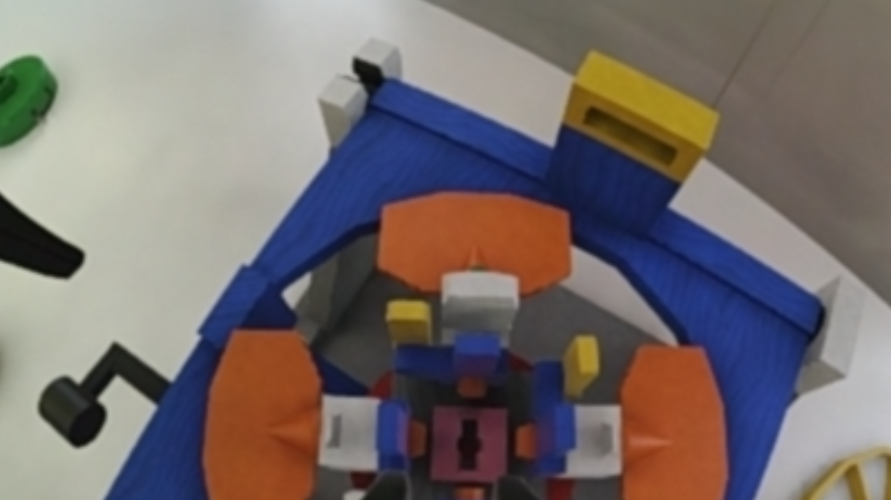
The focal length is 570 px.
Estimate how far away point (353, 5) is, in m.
0.508
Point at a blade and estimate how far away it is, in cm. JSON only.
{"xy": [253, 387], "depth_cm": 20.6}
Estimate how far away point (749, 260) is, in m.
0.235
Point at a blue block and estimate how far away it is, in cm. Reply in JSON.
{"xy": [557, 431], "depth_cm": 16.6}
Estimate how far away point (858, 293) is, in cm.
22.2
